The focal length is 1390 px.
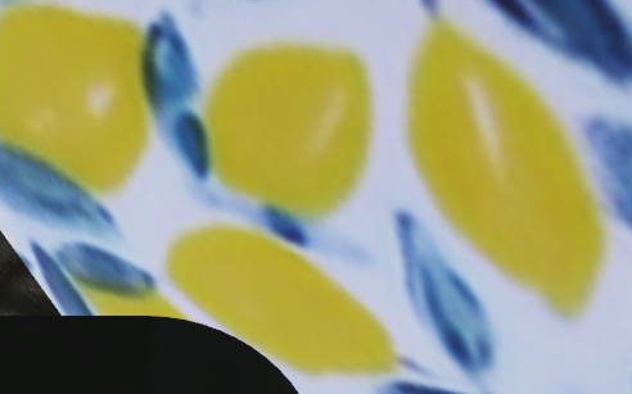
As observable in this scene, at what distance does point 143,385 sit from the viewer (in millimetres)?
41

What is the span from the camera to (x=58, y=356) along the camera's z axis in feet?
0.142

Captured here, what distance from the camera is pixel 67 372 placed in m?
0.042

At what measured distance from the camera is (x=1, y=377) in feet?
0.139

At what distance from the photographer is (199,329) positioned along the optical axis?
45mm

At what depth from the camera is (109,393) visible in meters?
0.041

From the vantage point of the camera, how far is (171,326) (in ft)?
0.148

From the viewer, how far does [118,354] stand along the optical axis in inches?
1.69
